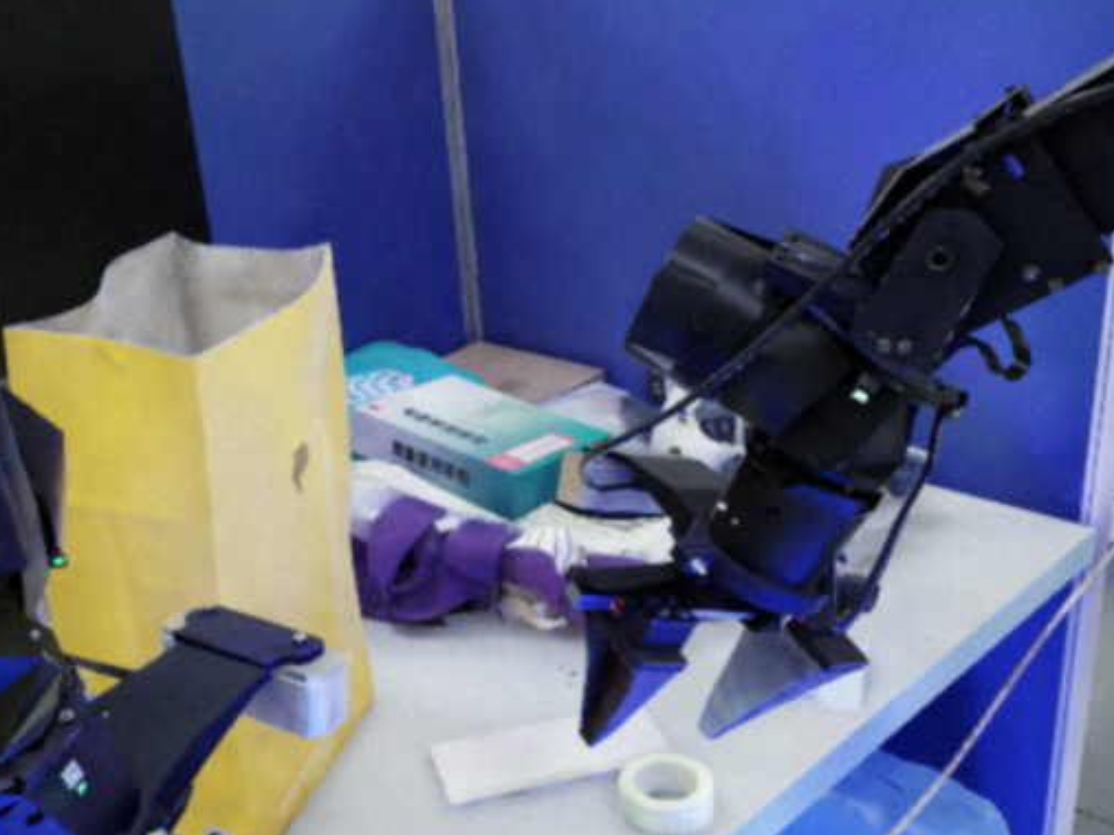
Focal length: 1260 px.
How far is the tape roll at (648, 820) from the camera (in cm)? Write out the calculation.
Actual size ~ 4.5 cm
Opposite edges: (619, 796), (712, 796)
Size in the image = 712 - 619 = 93 px
Distance = focal length * actual size / size in the image = 1260 * 4.5 / 93 = 61.0 cm
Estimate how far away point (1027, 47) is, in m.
0.775
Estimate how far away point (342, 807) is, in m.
0.660
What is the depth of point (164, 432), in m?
0.520
